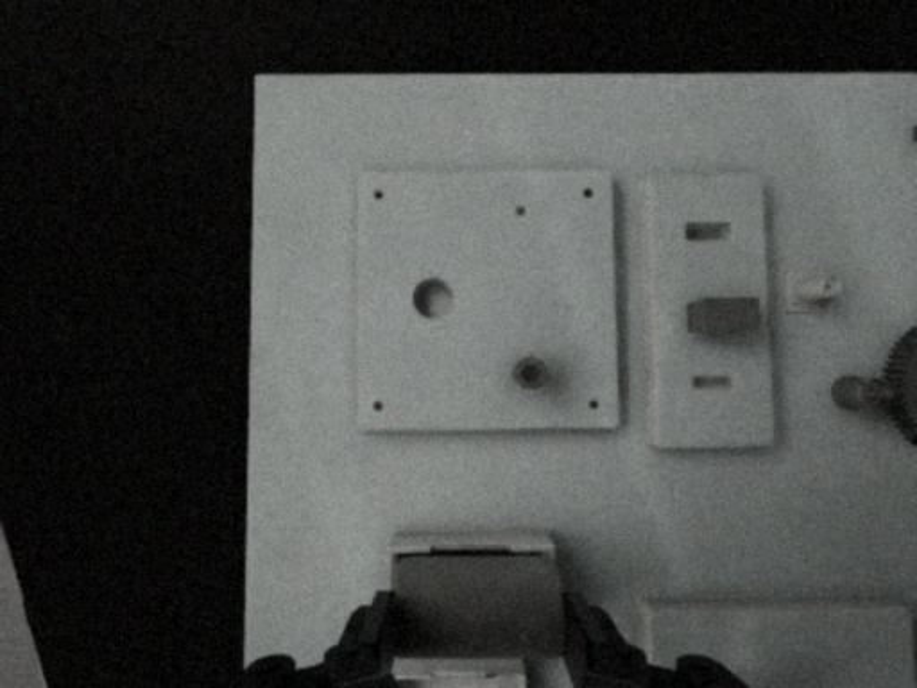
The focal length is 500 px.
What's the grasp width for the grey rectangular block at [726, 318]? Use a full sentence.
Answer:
A gripper closing on the grey rectangular block at [726, 318] needs an opening of about 1.4 cm.
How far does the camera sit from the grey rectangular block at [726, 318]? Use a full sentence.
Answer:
The depth of the grey rectangular block at [726, 318] is 19.7 cm.
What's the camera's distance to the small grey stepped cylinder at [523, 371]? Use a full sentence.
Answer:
In this image, the depth of the small grey stepped cylinder at [523, 371] is roughly 19.6 cm.
